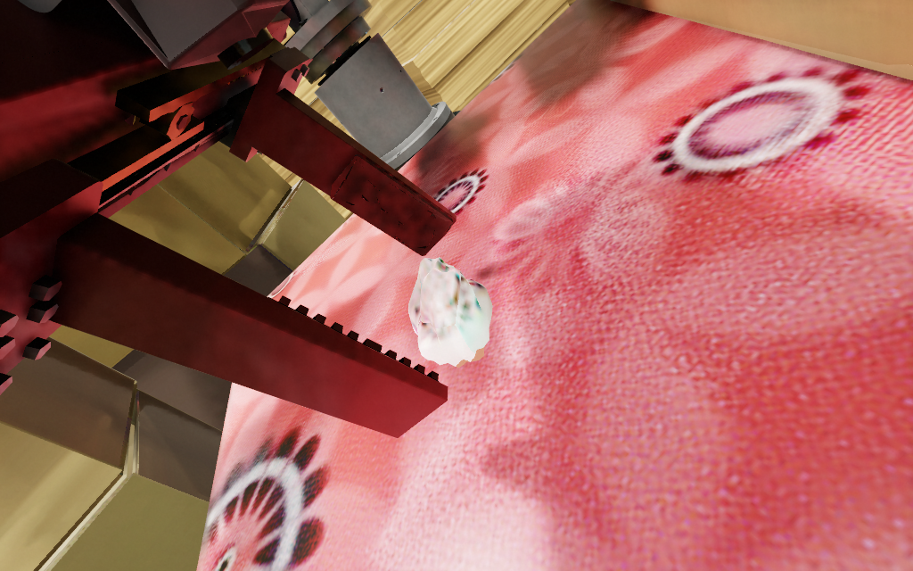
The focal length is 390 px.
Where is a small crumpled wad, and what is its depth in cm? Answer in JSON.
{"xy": [451, 321], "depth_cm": 12.8}
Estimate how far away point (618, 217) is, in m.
0.138
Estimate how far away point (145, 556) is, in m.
0.305
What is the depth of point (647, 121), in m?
0.166
